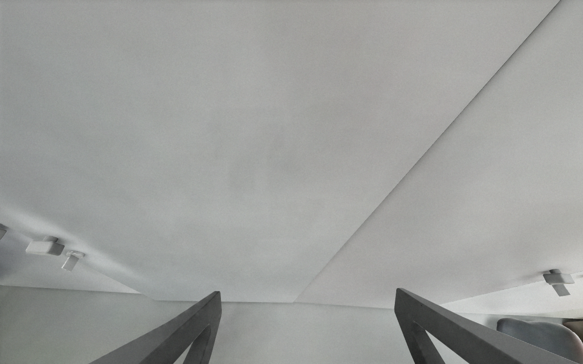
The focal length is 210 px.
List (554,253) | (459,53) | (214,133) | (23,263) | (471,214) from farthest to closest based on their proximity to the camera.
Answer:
(23,263) > (554,253) > (471,214) > (214,133) > (459,53)

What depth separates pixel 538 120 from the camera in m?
0.131

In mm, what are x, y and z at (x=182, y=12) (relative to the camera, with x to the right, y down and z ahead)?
(-45, -71, 88)

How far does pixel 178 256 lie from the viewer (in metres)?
0.320

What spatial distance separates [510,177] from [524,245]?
17.8 centimetres

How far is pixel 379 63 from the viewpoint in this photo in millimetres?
104

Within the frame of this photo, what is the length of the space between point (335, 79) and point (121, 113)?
0.413 feet

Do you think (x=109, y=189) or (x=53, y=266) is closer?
(x=109, y=189)

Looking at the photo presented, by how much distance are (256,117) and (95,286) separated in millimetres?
718

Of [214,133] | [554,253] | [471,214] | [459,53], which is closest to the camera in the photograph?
[459,53]

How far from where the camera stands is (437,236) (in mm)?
262

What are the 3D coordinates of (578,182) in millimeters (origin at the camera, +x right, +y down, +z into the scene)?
(238, 0, 174)

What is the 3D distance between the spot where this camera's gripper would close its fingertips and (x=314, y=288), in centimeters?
44.2

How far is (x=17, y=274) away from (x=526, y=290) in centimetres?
112.0

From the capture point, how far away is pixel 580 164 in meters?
0.159

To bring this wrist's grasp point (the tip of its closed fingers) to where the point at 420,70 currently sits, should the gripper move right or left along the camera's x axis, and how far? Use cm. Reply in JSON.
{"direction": "right", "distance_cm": 5.7}

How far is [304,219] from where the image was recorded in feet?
0.750

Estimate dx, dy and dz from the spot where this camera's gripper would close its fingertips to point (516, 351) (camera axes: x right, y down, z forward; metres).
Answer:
(0.050, -0.017, -0.053)

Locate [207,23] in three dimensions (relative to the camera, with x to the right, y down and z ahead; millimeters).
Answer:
(-36, -68, 91)

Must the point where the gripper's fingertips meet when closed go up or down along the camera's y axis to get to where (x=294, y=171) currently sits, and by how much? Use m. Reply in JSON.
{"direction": "up", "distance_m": 0.069}

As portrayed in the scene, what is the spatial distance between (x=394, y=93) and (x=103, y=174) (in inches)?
8.60

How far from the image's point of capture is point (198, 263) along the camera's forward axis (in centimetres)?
34.4

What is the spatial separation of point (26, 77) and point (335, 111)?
0.163m

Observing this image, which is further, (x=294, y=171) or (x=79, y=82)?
(x=294, y=171)

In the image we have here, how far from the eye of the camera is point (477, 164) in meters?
0.162

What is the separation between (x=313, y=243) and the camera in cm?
28.2

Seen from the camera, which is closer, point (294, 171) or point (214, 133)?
point (214, 133)
